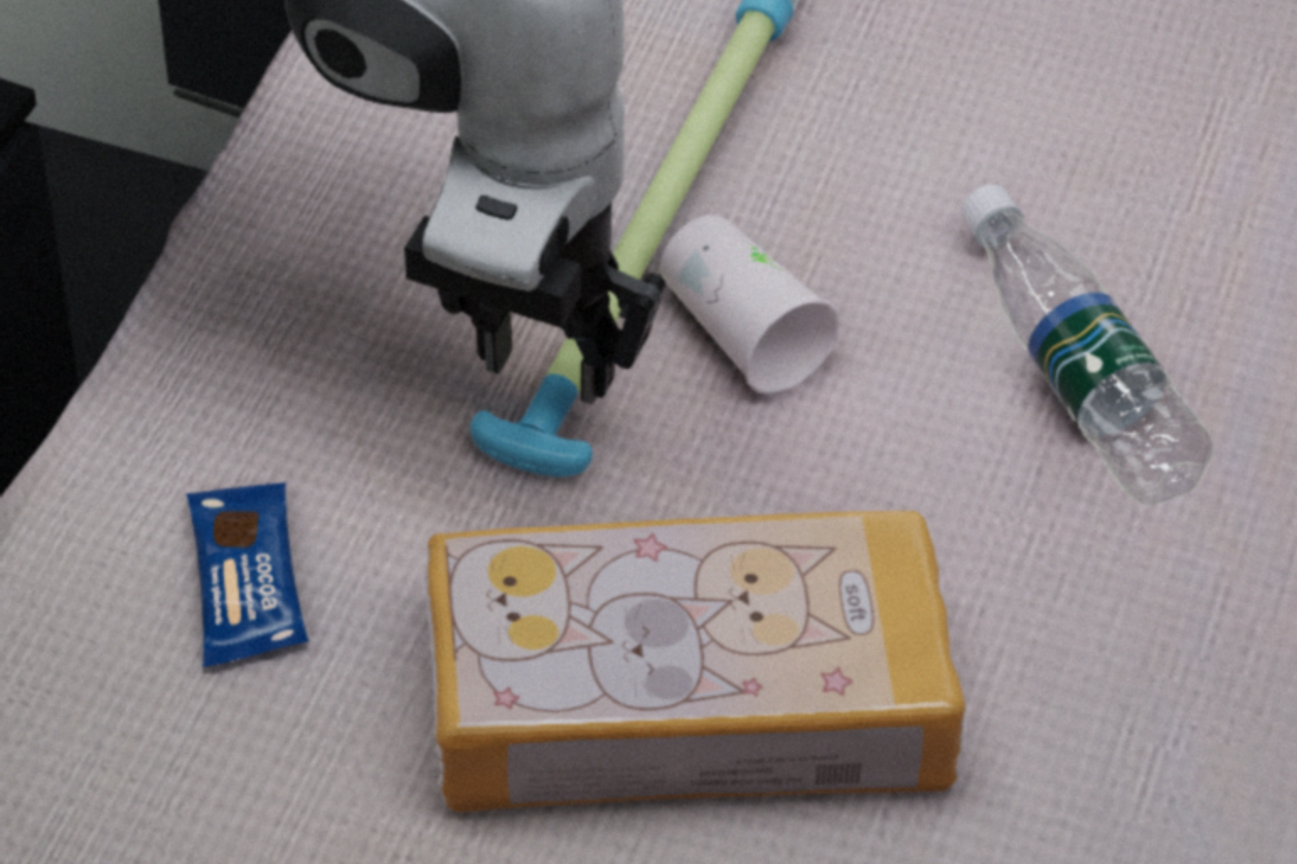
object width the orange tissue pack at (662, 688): 0.5 feet
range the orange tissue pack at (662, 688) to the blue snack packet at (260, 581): 0.8 feet
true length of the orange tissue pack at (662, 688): 0.9 feet
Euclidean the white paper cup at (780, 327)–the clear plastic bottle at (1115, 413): 0.7 feet
